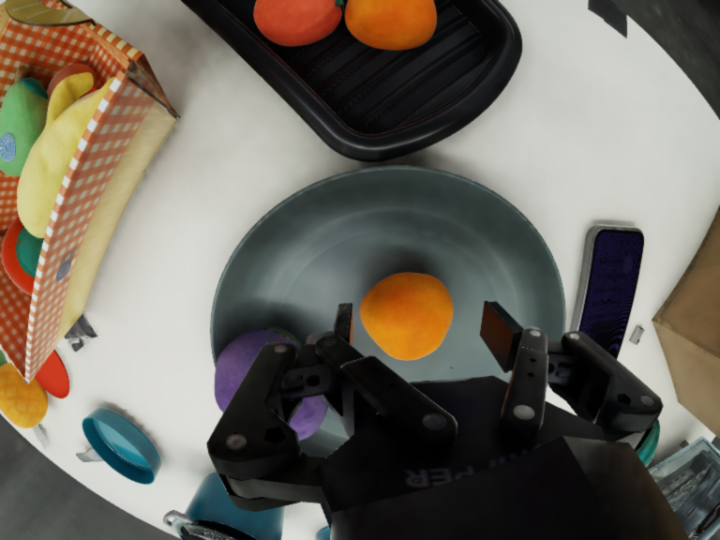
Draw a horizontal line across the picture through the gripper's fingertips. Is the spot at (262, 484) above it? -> no
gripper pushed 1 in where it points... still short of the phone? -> yes
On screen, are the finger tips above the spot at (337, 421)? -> yes
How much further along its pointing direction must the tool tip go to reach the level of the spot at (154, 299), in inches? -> 1.9 in
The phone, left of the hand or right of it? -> right
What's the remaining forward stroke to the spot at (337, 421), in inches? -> 1.6 in
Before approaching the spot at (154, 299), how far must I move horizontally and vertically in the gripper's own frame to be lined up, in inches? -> 8.1 in to the left / 0.6 in down
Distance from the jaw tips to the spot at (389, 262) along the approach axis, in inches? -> 1.7 in
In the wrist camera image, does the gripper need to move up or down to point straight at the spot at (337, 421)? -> down
